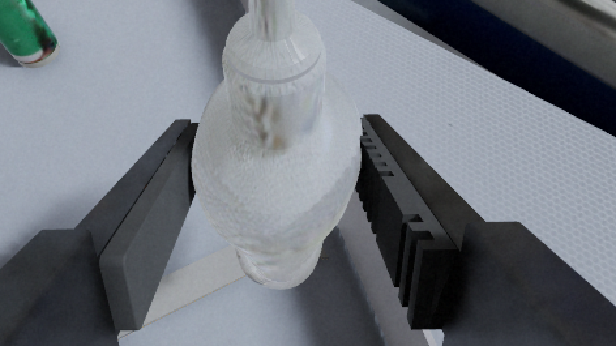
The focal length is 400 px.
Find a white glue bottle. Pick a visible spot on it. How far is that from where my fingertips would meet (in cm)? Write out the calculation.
Where the fingertips would meet: pixel (276, 142), depth ≈ 9.8 cm
White glue bottle: pixel (244, 169), depth ≈ 7.2 cm
Ahead = object depth − fingertip depth = 7.2 − 9.8 = -2.6 cm
Right of the fingertips ≈ -0.6 cm
Down from the fingertips ≈ 0.7 cm
Total distance = √(ahead² + right² + down²) = √((-2.6)² + (-0.6)² + 0.7²) = 2.8 cm
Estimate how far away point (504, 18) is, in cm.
40.4
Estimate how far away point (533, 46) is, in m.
0.396
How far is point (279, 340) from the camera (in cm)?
18.9
